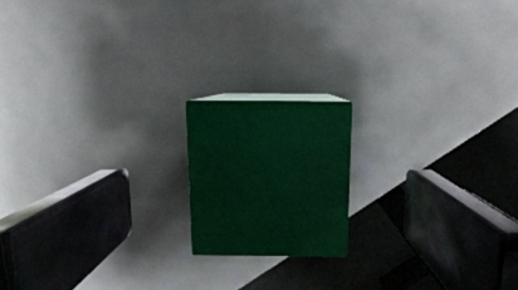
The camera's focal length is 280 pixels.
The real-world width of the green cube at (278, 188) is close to 0.049 m.
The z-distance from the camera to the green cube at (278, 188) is 0.085 m.
